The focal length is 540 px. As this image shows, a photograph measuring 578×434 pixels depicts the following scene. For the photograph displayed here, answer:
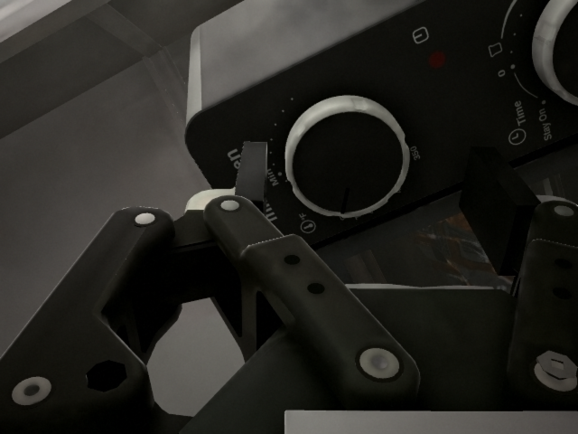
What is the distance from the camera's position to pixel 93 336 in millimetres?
85

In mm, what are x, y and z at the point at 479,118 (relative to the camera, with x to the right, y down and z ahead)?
(68, -35, 191)

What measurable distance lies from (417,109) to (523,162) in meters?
0.050

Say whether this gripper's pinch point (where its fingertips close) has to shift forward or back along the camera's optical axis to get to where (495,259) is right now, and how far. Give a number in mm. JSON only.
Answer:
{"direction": "back", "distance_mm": 29}

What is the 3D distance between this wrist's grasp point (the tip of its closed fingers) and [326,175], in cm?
1.5

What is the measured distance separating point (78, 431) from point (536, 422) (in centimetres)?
6.0

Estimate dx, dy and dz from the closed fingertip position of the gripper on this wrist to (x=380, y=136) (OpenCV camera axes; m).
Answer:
(0.006, -0.010, 0.003)

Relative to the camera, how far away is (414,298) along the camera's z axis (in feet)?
0.325

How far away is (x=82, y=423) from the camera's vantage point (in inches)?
2.89

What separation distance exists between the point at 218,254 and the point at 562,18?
0.404 ft

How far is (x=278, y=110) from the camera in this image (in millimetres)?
187

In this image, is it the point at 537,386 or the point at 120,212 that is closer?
the point at 537,386

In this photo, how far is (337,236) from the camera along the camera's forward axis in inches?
8.78

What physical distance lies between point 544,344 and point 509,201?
0.061 metres

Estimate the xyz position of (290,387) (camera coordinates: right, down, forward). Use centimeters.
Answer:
(0.0, 2.5, 8.0)

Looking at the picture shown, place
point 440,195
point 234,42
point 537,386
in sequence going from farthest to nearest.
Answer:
1. point 234,42
2. point 440,195
3. point 537,386

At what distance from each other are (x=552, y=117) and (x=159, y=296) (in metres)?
0.152

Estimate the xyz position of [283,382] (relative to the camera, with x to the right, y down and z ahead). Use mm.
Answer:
(-1, 25, 81)

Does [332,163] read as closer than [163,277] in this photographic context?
No

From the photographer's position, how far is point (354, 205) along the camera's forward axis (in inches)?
7.43

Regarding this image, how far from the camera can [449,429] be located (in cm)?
6.6

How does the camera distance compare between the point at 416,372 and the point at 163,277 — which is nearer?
the point at 416,372

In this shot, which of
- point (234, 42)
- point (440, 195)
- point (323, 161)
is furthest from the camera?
point (234, 42)

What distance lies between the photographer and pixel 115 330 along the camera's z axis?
0.312 ft

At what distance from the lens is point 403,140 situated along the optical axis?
0.577 ft

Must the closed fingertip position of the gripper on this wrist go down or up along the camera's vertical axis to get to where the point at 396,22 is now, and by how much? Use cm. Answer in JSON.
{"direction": "up", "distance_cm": 4.6}

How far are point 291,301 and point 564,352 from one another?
4.2 centimetres
